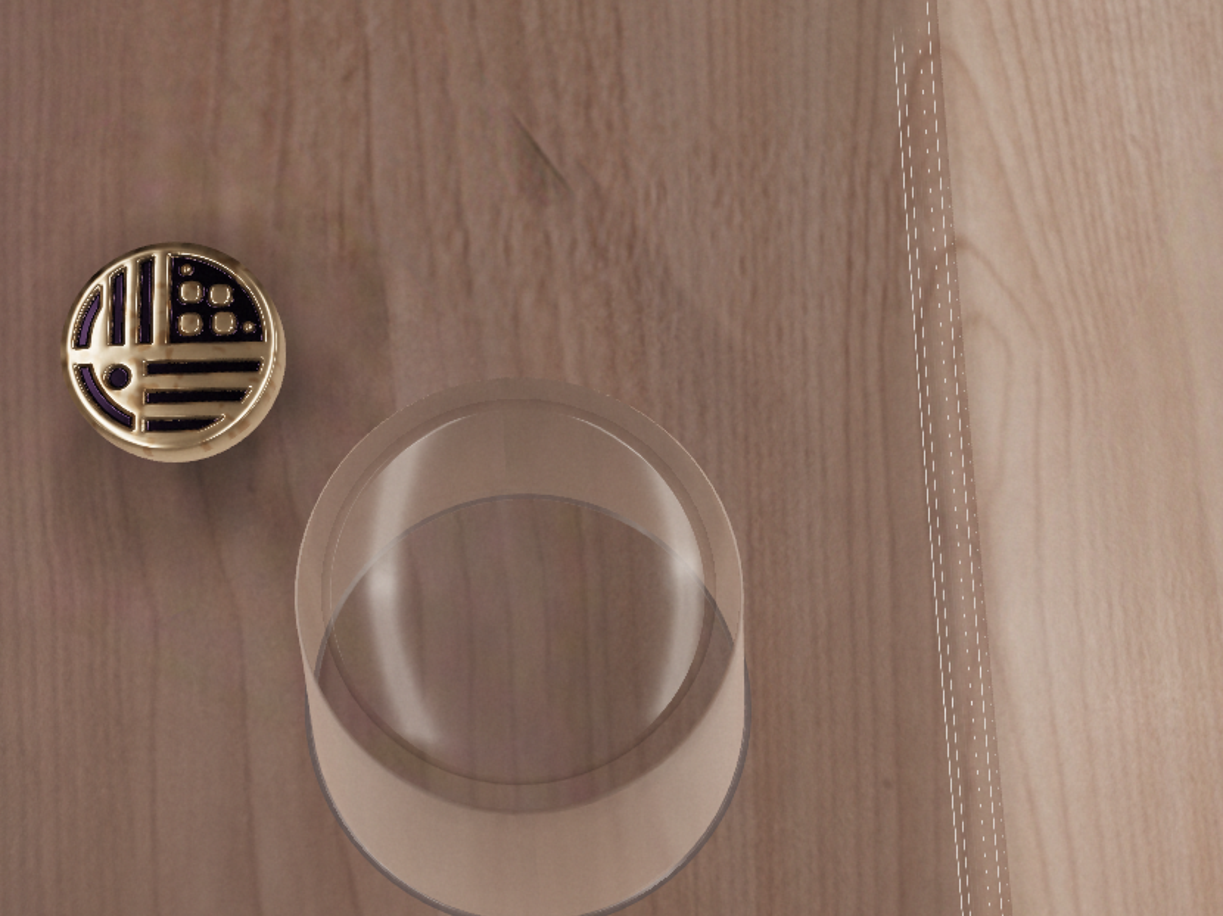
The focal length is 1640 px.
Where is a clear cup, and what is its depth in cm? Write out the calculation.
Pixel: (456, 737)
Opposite edges: (300, 648), (743, 648)
Size in pixels = 743 − 300 = 443 px
True size ≈ 4.5 cm
Depth = focal length × true size ÷ size in pixels = 1640 × 4.5 ÷ 443 = 16.7 cm
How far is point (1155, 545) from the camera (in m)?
0.27
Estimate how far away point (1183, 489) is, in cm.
27.0
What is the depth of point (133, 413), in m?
0.24
